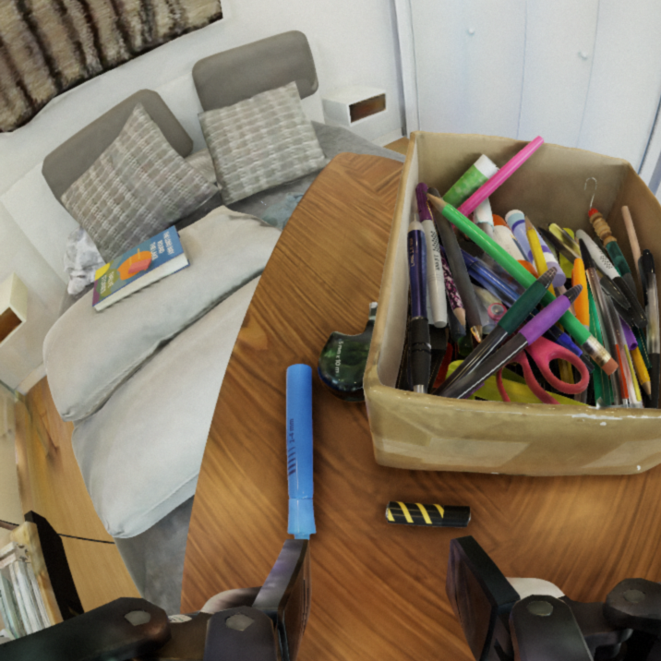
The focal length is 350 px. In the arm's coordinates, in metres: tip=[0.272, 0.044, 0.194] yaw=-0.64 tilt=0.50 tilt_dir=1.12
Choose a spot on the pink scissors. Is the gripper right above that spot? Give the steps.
Pink scissors: pixel (551, 350)
Spot straight below the gripper: (386, 555)
Error right in the picture ≈ 0.099 m
Error up in the picture ≈ 0.100 m
Picture right, in the arm's axes = (cos(yaw), sin(yaw)) = (cos(-0.64), sin(-0.64)) = (0.802, -0.597)
Picture up, in the arm's axes = (-sin(yaw), cos(yaw)) = (0.597, 0.802)
Move = error right × picture right + error up × picture up = 0.099 × (0.802, -0.597) + 0.100 × (0.597, 0.802) = (0.139, 0.021) m
Goal = tip + move = (0.272, 0.044) + (0.139, 0.021) = (0.411, 0.065) m
Length of the move = √(0.139² + 0.021²) = 0.141 m
Lined up (within 0.02 m)? 0.141 ≥ 0.02, so no
